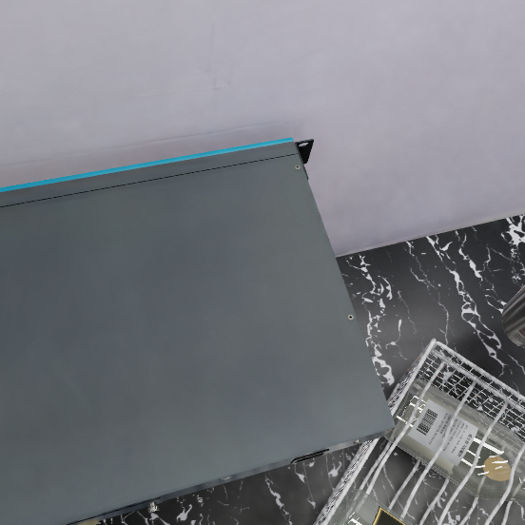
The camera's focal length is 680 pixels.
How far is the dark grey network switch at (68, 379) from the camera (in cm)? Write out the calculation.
Actual size ~ 29.3 cm
Opposite edges: (27, 183), (99, 524)
Apparent size = sqrt((99 - 27)**2 + (524 - 183)**2) = 349 px
Distance = focal length * actual size / apparent size = 680 * 29.3 / 349 = 57.1 cm
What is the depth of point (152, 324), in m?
0.564
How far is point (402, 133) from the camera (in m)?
0.752
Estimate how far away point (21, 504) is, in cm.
49.6
